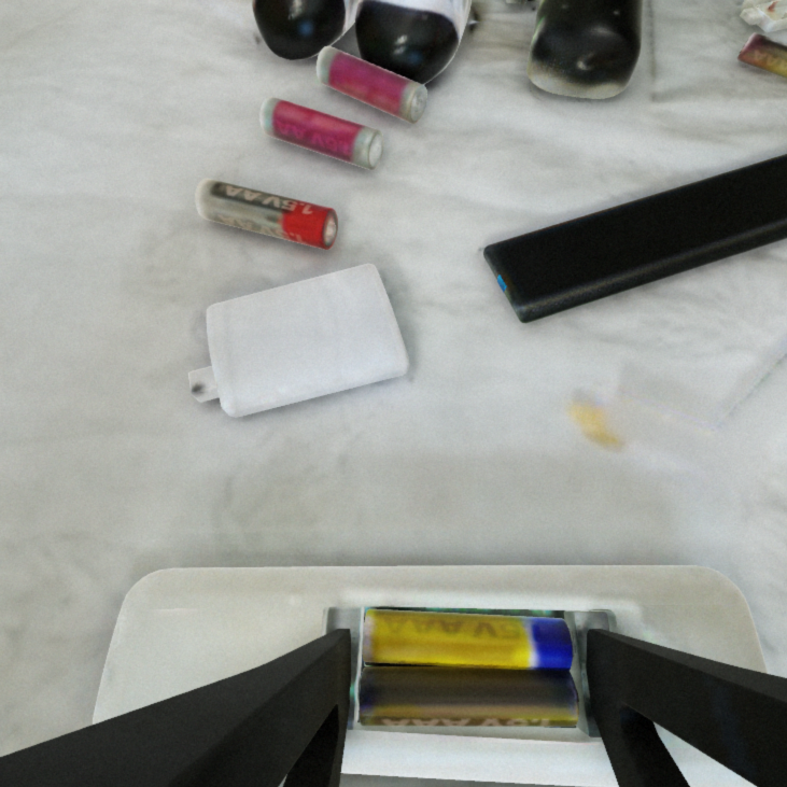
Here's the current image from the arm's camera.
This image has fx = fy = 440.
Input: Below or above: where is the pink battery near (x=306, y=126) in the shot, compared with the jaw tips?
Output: above
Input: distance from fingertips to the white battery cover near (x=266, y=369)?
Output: 3.6 inches
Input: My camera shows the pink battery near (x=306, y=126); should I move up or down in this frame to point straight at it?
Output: up
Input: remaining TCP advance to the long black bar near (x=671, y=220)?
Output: 2.9 inches
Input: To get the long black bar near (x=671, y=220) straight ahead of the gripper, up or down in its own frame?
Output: up
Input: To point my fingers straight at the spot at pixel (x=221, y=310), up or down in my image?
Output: up
